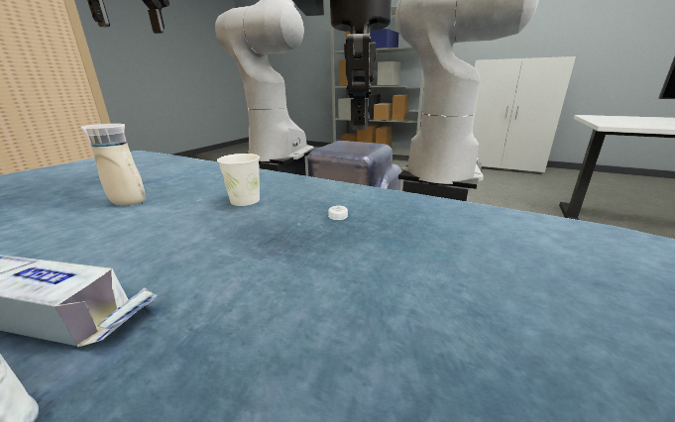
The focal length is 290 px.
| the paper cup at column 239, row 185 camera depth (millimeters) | 530 |
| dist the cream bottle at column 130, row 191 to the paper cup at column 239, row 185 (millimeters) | 205 |
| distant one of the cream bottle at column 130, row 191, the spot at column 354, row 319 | cream bottle at column 130, row 191 |
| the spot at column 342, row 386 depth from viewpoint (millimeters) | 220 |
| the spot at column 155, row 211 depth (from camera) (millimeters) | 536 |
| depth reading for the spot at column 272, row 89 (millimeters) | 794 |
